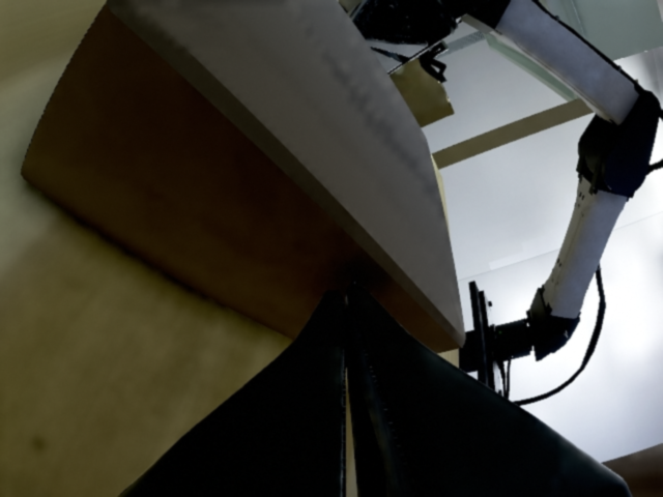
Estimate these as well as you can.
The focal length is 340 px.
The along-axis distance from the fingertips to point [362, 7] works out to 7.4 inches.
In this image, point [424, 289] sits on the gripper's right.
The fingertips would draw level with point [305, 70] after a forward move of 0.8 inches.
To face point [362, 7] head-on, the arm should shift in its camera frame up.
